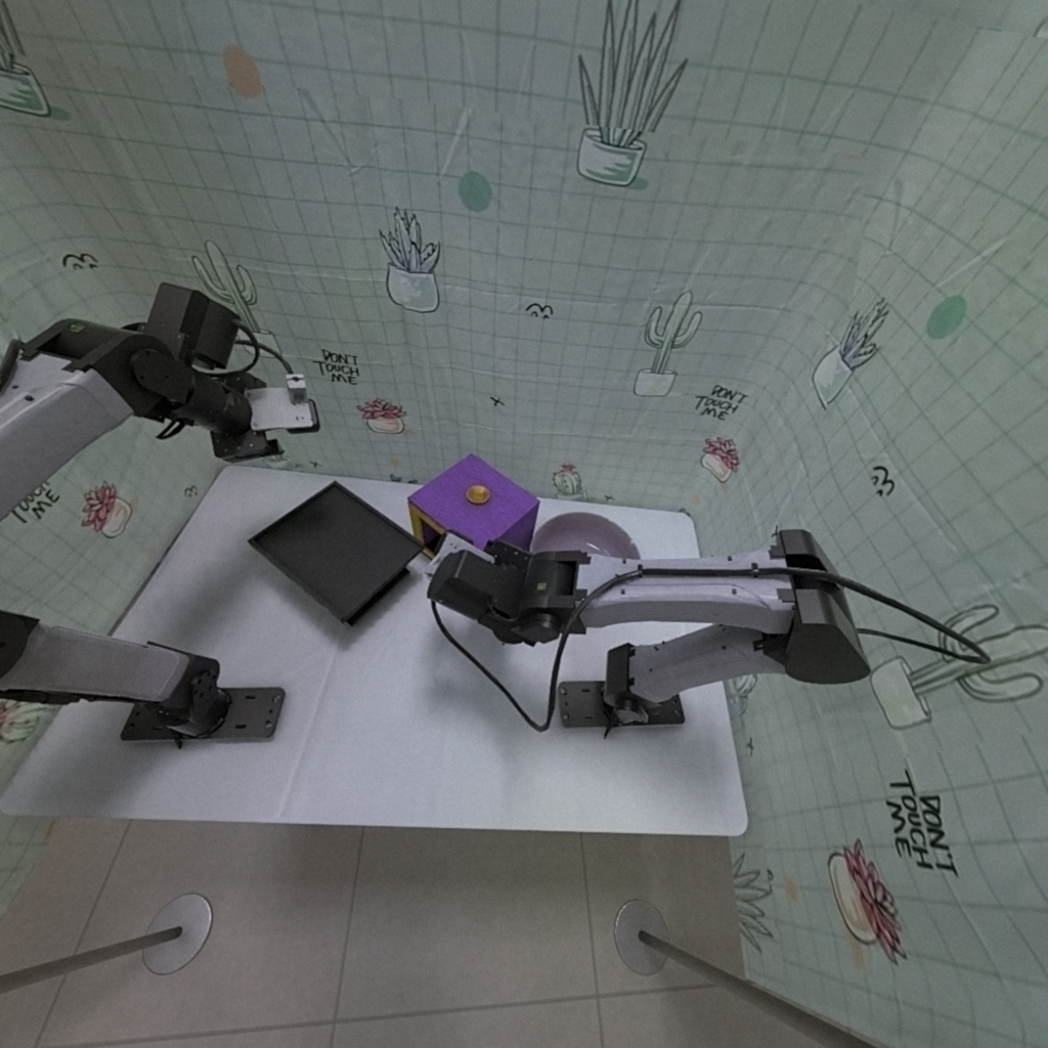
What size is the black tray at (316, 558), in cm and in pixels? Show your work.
Physical size ≈ 21.8 cm
Opposite edges: (294, 508), (391, 590)
Size in pixels = √((391 - 294)² + (590 - 508)²) = 127 px
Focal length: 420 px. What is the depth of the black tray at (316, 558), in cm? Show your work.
Depth = focal length × physical size / size in pixels = 420 × 21.8 / 127 = 72.1 cm
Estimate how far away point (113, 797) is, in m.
0.56
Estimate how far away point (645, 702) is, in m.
0.56
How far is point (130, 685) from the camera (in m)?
0.45
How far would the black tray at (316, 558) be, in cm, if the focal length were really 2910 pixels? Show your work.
Depth = focal length × physical size / size in pixels = 2910 × 21.8 / 127 = 499.5 cm
